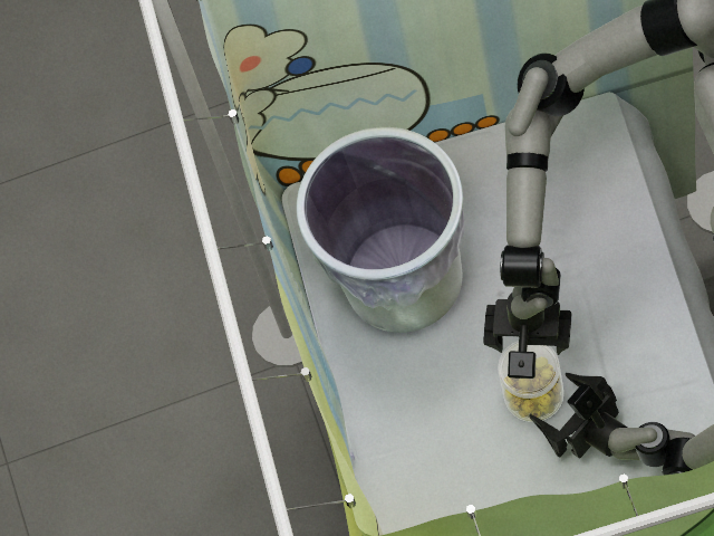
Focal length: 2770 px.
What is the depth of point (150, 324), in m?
5.51
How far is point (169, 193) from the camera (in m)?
5.63
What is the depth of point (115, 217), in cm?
562.6
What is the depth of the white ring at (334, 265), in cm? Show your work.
Real size ≈ 26.6 cm
Edges: (296, 203), (462, 203)
Size in the image = 462 - 296 = 166 px
Distance = focal length × real size / size in the image = 2770 × 26.6 / 166 = 443.9 cm
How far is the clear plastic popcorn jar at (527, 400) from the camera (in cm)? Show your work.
Real size ≈ 9.4 cm
Edges: (506, 404), (563, 394)
Size in the image = √((563 - 506)² + (404 - 394)²) = 58 px
Distance = focal length × real size / size in the image = 2770 × 9.4 / 58 = 448.9 cm
